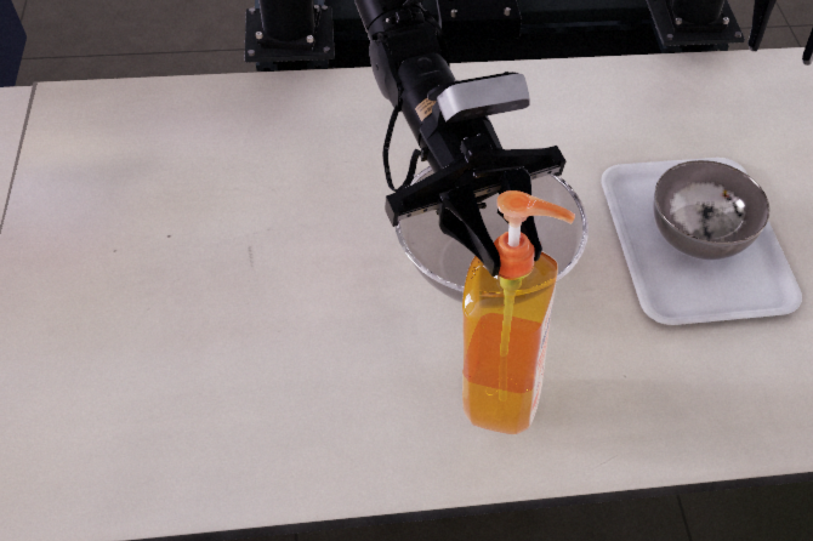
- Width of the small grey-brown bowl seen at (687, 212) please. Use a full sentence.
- The width of the small grey-brown bowl seen at (687, 212) is about 0.137 m.
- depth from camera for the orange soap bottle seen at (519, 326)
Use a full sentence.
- The camera is separated from the orange soap bottle seen at (519, 326) by 0.733 m.
